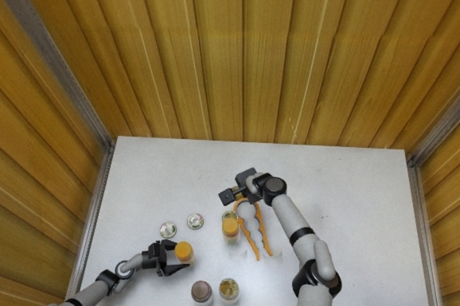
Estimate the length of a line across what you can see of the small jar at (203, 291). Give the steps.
Physical span: about 6.2 cm
Edges: (192, 298), (211, 288)
Apparent span = sqrt((211 - 192)^2 + (298 - 288)^2) = 21 px
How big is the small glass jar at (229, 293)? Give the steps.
Physical span: about 8.1 cm
Edges: (229, 278), (229, 304)
Apparent span = 304 - 278 = 26 px
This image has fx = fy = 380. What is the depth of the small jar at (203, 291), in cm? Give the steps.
Distance from the camera = focal length * physical span / apparent span = 380 * 6.2 / 21 = 112.2 cm
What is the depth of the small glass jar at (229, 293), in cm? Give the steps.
Distance from the camera = focal length * physical span / apparent span = 380 * 8.1 / 26 = 118.4 cm
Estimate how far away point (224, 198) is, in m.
1.148
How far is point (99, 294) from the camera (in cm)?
109.2
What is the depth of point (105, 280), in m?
1.146
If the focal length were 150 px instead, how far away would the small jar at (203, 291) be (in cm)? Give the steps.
Distance from the camera = focal length * physical span / apparent span = 150 * 6.2 / 21 = 44.3 cm
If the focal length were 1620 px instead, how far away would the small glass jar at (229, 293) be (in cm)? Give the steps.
Distance from the camera = focal length * physical span / apparent span = 1620 * 8.1 / 26 = 504.7 cm
